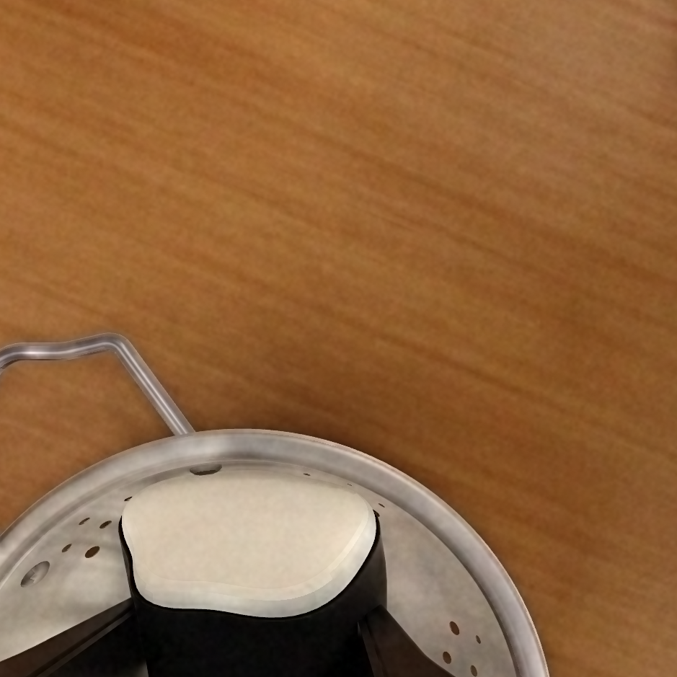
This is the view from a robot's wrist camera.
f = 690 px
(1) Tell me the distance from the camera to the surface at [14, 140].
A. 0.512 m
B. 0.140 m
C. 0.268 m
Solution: B
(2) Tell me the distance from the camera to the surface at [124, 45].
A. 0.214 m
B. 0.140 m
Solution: B
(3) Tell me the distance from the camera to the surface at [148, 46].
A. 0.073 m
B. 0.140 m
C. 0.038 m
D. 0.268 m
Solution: B
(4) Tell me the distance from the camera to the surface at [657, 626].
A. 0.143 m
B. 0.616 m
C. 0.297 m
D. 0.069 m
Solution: A
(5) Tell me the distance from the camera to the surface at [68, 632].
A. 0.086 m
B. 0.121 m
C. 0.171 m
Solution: A
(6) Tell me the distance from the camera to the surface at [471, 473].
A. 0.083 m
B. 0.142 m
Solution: B
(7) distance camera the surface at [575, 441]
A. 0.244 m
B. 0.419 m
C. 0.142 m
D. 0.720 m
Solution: C
